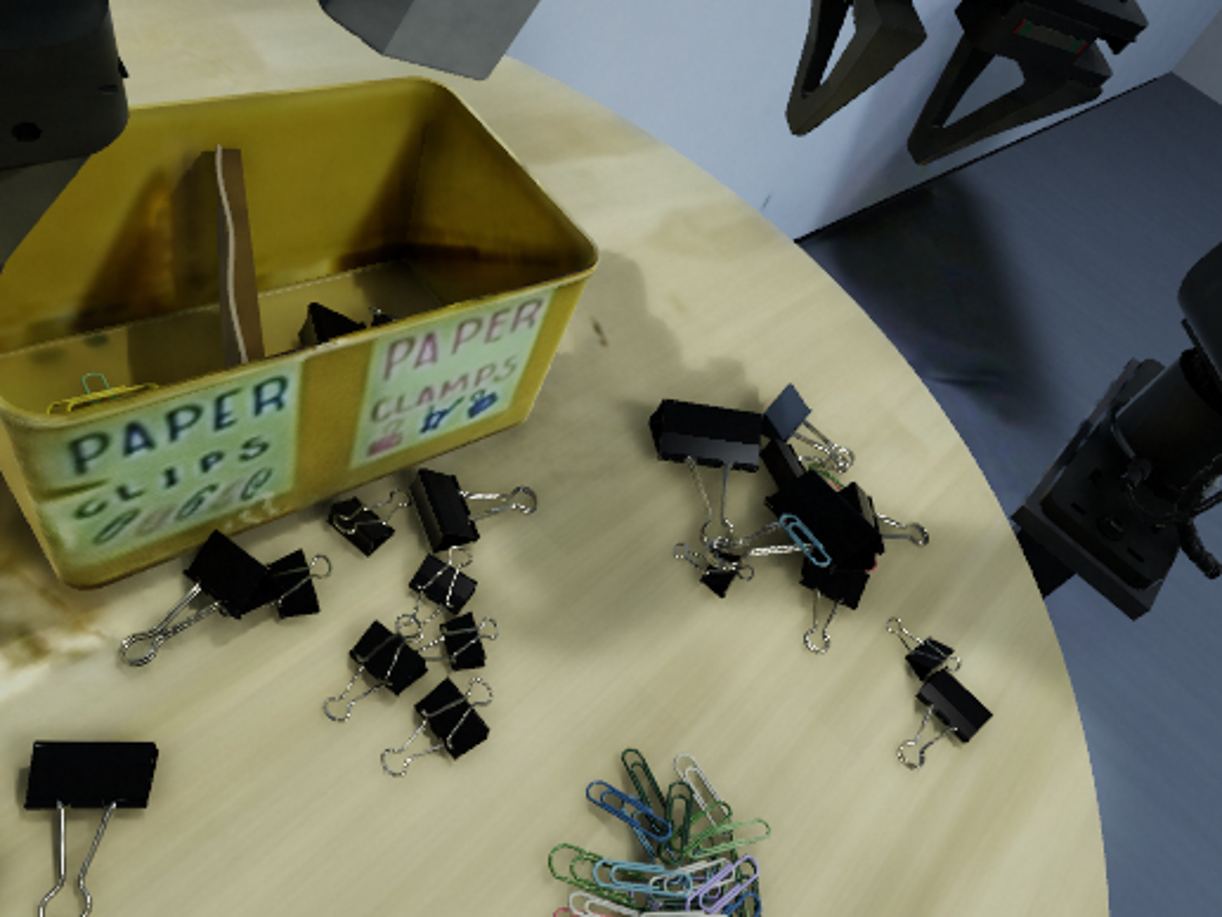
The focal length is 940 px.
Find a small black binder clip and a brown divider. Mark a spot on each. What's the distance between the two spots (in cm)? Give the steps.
Small black binder clip: at (438, 712), depth: about 32.8 cm
Brown divider: at (239, 246), depth: about 32.6 cm
Difference in the image plane: about 17.6 cm
Depth difference = 32.8 - 32.6 = 0.2 cm
Straight-line distance = sqrt(difference in the image plane^2 + depth difference^2) = sqrt(17.6^2 + 0.2^2) = 17.6 cm
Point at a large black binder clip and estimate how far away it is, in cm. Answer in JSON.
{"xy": [731, 438], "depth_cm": 45.1}
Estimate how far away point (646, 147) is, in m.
0.614
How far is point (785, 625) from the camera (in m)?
0.412
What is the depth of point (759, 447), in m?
0.475
